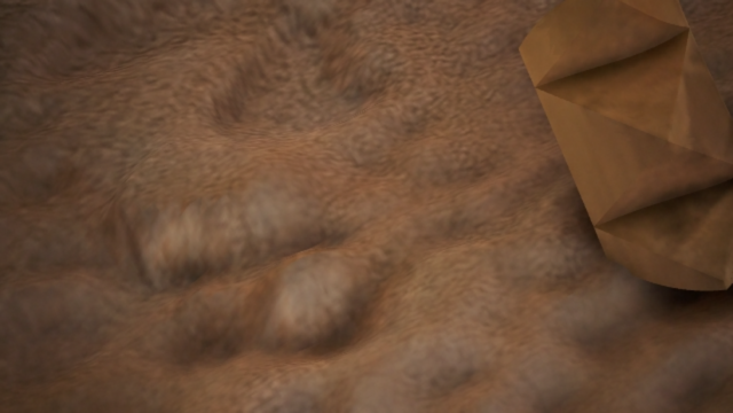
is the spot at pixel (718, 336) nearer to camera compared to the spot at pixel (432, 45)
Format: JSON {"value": true}
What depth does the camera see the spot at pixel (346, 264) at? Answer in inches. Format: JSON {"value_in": 18.1}
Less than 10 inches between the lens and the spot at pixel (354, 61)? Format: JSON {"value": false}
